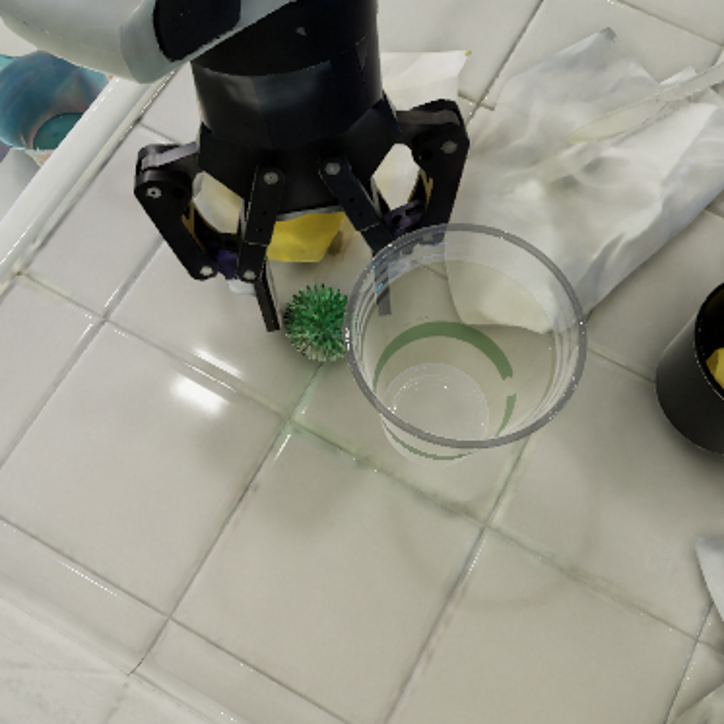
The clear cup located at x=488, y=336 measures 94 mm across.
